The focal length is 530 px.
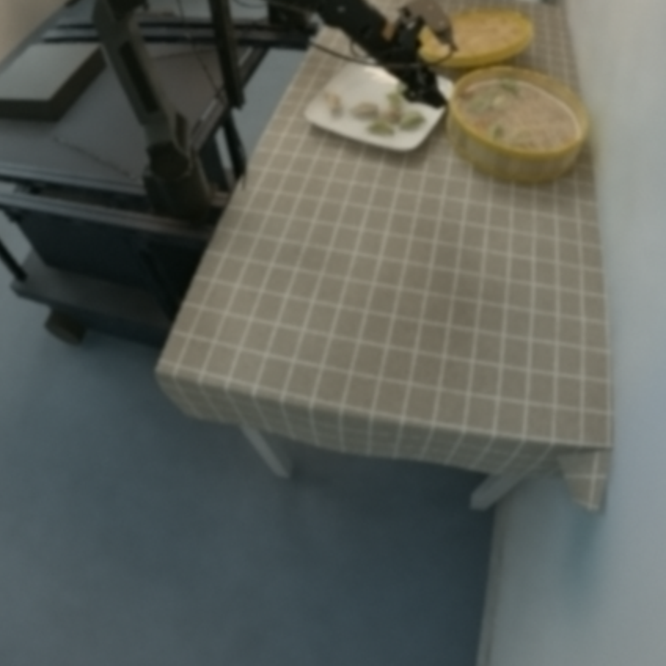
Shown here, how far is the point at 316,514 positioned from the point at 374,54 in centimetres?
111.1

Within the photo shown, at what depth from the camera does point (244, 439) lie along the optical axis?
4.753ft

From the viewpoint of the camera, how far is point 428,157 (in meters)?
0.895

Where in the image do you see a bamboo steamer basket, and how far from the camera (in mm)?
[483,159], 854 mm

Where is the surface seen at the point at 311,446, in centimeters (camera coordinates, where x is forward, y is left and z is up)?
(142.8, 6.2, -31.3)

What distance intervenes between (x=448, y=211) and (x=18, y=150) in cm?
95.2

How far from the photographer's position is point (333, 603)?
122.3cm

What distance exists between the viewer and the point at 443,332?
728 mm

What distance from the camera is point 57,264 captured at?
142.2 cm

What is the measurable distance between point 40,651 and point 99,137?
1361mm

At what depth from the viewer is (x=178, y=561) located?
1.291 metres

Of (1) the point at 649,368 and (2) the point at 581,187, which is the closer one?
(1) the point at 649,368

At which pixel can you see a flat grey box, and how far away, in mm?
(73, 71), 1022 mm

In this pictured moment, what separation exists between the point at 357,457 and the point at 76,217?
925mm

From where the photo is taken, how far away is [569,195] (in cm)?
83.6

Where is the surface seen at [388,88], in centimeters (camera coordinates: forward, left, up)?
(99.0, -10.7, 49.8)

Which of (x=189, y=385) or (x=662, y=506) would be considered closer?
(x=662, y=506)

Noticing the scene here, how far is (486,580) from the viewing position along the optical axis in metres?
1.218

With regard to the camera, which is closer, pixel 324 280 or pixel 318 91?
pixel 324 280
